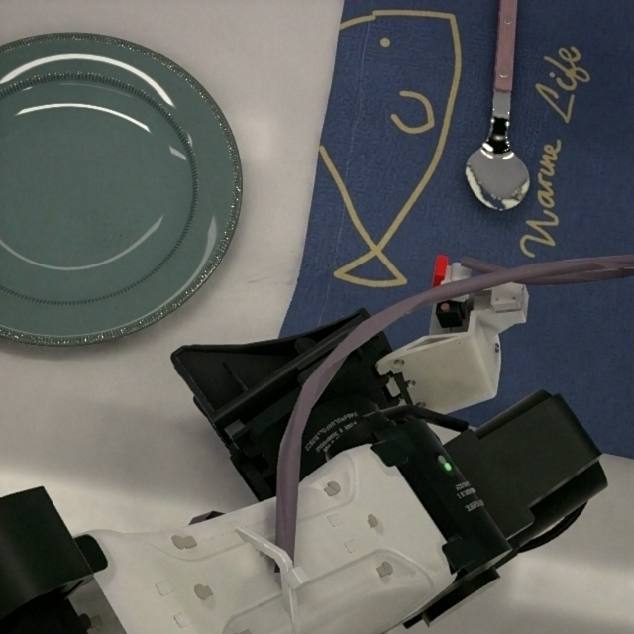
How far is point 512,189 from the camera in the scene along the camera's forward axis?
84.9 centimetres

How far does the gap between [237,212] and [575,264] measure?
355 millimetres

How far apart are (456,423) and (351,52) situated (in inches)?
14.74

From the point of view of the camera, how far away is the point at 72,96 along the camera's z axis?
85.4 cm

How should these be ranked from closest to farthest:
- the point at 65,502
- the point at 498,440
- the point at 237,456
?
the point at 498,440, the point at 237,456, the point at 65,502

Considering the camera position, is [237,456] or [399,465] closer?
[399,465]

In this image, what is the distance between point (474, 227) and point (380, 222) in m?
0.063

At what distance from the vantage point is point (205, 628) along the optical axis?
1.216ft

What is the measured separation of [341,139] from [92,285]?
0.196 meters

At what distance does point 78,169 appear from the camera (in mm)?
839

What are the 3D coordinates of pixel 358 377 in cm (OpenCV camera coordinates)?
(2.1, 3.1, 65.0)

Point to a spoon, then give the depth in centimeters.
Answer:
[487,170], 86.1 centimeters

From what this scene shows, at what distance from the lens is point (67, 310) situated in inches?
31.18

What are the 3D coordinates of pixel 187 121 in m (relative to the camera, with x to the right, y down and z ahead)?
(-0.086, -0.130, 0.843)

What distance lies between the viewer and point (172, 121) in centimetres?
84.5

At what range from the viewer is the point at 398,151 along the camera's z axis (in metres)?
0.864

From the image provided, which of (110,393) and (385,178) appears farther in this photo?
(385,178)

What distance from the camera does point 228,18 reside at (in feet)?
2.932
